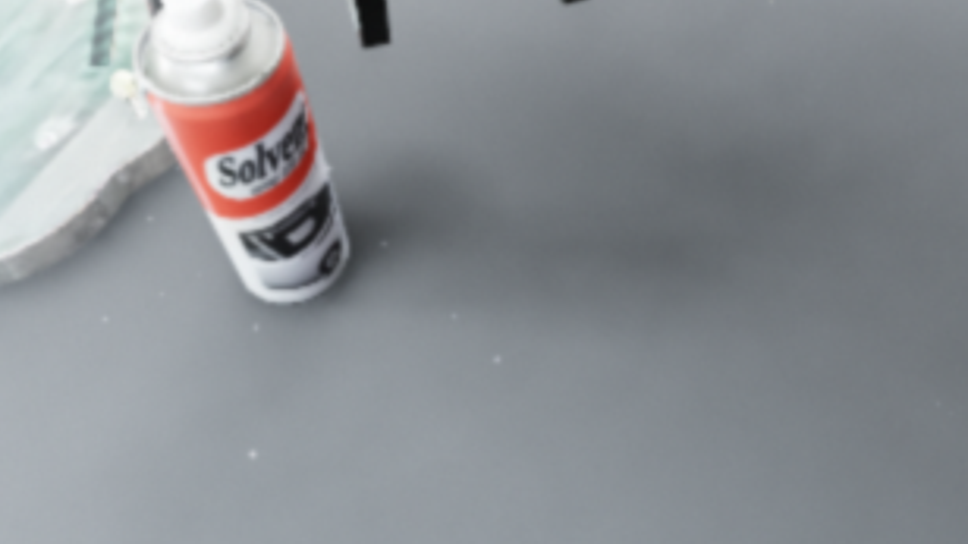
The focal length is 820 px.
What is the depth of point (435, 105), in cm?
44.6
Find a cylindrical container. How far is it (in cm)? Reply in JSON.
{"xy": [249, 70], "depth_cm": 26.9}
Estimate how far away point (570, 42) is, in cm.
47.2
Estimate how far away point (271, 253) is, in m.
0.34
